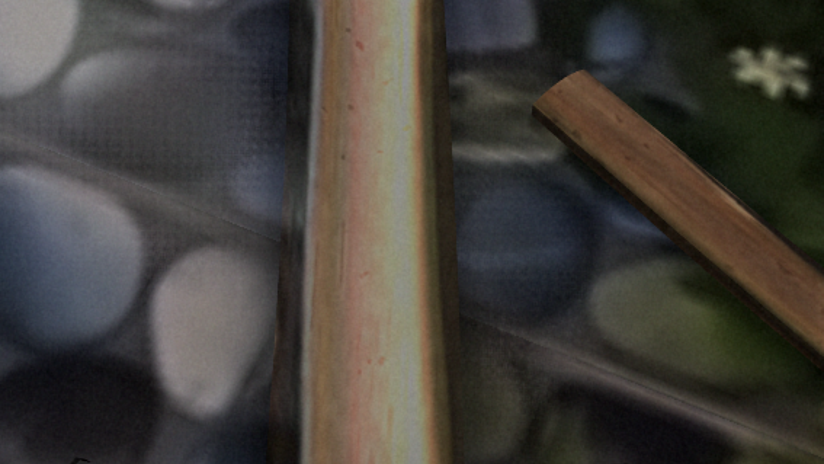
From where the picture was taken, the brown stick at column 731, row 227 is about 19.4 centimeters away.
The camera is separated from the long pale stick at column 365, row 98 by 21.2 centimeters.
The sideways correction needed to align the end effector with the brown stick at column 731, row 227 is 8.7 centimeters right.
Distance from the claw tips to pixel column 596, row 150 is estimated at 10.8 centimeters.
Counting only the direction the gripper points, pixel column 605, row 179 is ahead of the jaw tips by 8.7 centimeters.
